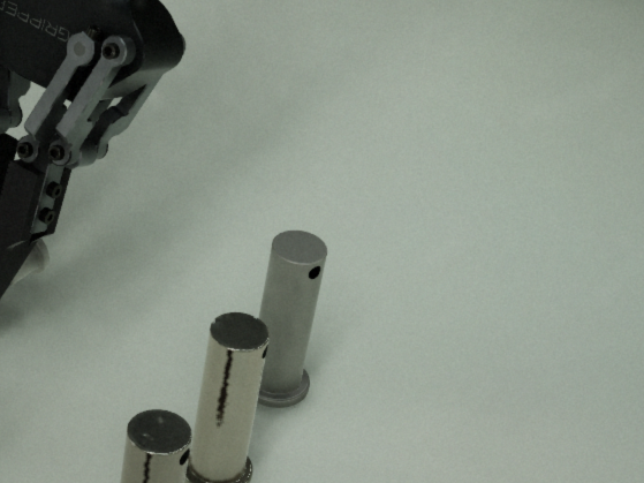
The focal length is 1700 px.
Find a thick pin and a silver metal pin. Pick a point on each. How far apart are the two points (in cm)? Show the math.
Thick pin: at (287, 294), depth: about 59.5 cm
Silver metal pin: at (226, 393), depth: about 55.6 cm
Difference across the image: about 3.6 cm
Depth difference = 59.5 - 55.6 = 3.9 cm
Total distance = sqrt(difference across the image^2 + depth difference^2) = sqrt(3.6^2 + 3.9^2) = 5.3 cm
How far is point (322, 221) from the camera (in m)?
0.720
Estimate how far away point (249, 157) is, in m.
0.751
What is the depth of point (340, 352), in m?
0.653
